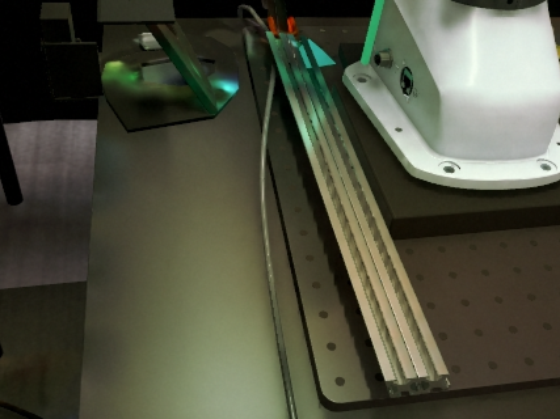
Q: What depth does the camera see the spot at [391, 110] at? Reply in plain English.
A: Along the camera's viewing axis, the spot at [391, 110] is 0.538 m out.
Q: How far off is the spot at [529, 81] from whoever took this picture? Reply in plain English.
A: The distance between the lens and the spot at [529, 81] is 0.471 m.
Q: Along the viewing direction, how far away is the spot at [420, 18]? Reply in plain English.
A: The camera sees the spot at [420, 18] at a depth of 0.496 m.
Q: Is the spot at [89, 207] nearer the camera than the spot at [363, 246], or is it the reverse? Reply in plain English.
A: Measured from the camera, the closer of the spot at [89, 207] and the spot at [363, 246] is the spot at [363, 246].
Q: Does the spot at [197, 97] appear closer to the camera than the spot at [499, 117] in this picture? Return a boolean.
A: false
